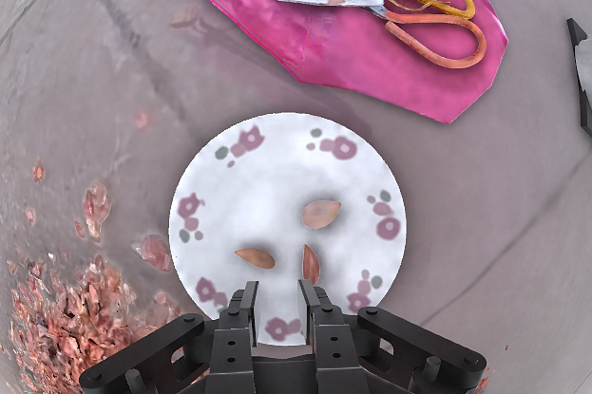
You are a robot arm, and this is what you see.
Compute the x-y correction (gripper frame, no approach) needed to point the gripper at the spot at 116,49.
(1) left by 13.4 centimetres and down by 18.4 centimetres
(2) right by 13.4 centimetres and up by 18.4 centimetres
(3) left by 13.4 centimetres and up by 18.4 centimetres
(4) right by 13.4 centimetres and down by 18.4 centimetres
(3) left by 13.4 centimetres and up by 18.4 centimetres

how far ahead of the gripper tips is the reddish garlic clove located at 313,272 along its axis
2.9 centimetres

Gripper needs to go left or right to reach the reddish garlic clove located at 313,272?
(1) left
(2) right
(2) right

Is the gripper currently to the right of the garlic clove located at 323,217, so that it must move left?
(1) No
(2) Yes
(1) No

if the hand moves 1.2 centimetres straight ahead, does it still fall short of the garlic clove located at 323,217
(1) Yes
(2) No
(1) Yes

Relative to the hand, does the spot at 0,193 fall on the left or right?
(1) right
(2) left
(2) left

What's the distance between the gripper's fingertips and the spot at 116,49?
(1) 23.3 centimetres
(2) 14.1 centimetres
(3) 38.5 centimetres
(1) 23.3 centimetres

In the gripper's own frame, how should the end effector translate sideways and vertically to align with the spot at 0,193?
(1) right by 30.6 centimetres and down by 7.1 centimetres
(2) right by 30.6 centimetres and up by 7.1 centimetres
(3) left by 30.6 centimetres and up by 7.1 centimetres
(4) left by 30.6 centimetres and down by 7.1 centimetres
(3) left by 30.6 centimetres and up by 7.1 centimetres

